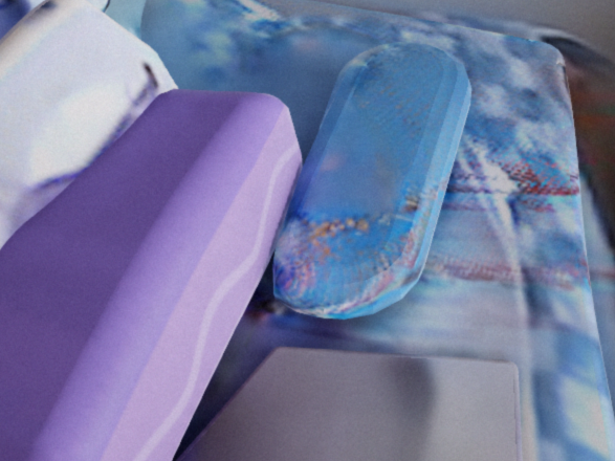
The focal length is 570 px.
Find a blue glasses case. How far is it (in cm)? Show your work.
Location: (365, 143)
Opposite edges: (305, 162), (443, 201)
Apparent size = sqrt((443 - 305)^2 + (201 - 162)^2) = 143 px
True size ≈ 5.9 cm
Depth = focal length * true size / apparent size = 570 * 5.9 / 143 = 23.5 cm
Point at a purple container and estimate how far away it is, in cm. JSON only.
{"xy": [53, 357], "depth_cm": 15.0}
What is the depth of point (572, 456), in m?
0.19
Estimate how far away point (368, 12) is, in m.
0.33
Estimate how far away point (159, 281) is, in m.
0.16
